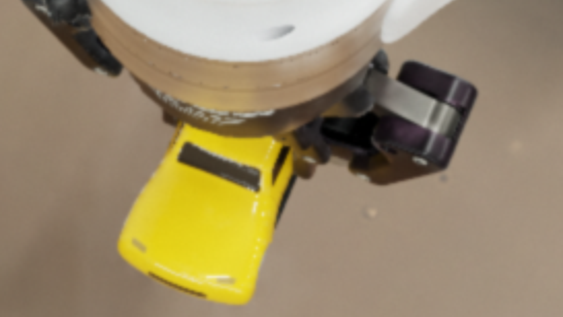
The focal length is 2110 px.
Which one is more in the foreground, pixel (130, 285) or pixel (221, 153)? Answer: It's pixel (221, 153).
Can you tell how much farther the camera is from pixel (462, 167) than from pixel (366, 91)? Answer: About 225 mm.
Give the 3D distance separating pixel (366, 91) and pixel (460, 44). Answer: Around 239 mm.
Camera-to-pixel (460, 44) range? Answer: 834 mm, roughly.
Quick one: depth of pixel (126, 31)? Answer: The camera is 496 mm from pixel (126, 31).
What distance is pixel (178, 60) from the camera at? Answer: I'd say 495 mm.
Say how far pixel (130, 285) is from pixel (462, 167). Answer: Best guess: 138 mm.
